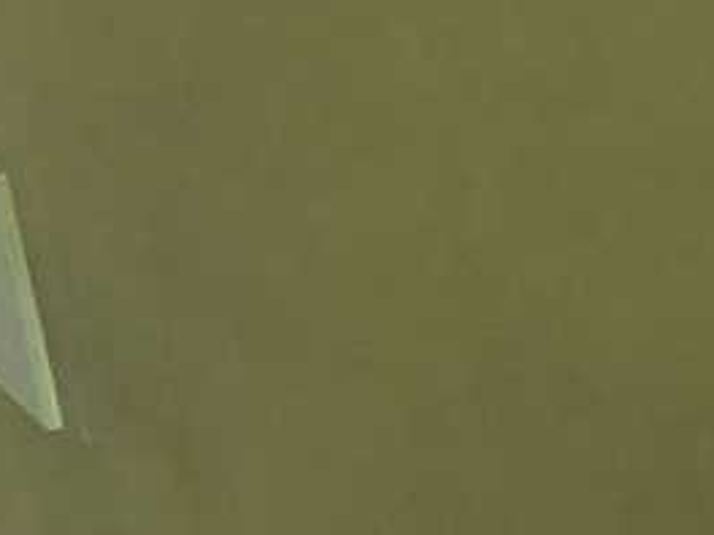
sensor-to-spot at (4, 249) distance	0.56 meters
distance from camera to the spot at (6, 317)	0.59 meters
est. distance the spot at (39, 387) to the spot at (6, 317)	0.03 meters
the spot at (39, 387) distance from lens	0.60 meters
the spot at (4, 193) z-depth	0.54 meters
